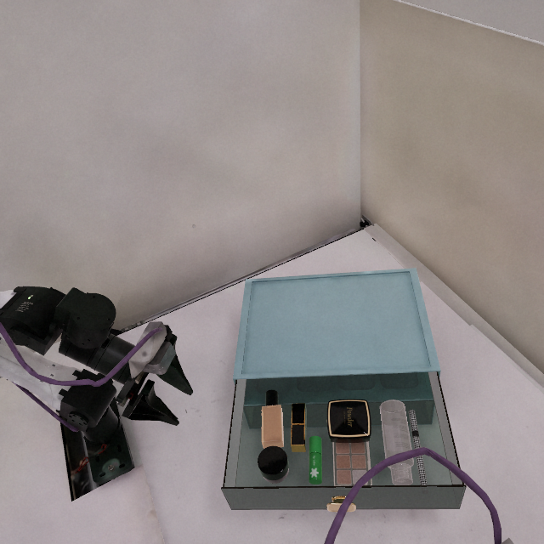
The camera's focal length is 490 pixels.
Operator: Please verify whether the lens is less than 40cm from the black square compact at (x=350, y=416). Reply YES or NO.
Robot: NO
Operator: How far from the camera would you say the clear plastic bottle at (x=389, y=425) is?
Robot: It's about 73.9cm away.
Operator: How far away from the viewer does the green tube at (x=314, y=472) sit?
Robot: Depth: 72.0cm.
